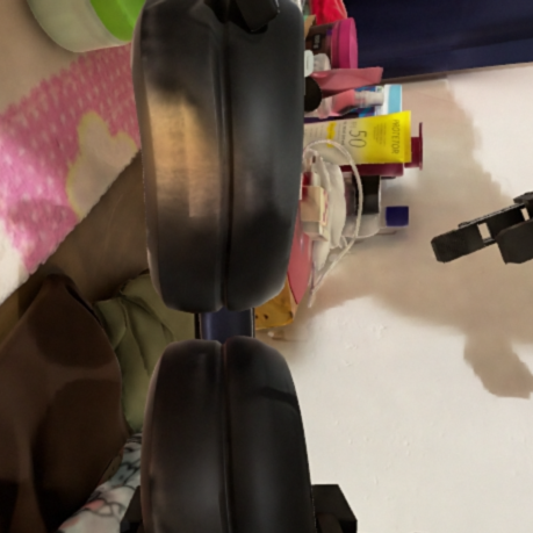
Q1. Which way and how far, horizontally and vertically, to line the fingers up with the white charger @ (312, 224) (millimetres)?
A1. 85 to the right; 95 up

Q2. how far is the white charger in front of gripper along the direction its pointing
Measure in millimetres. Digits only.
A2. 407

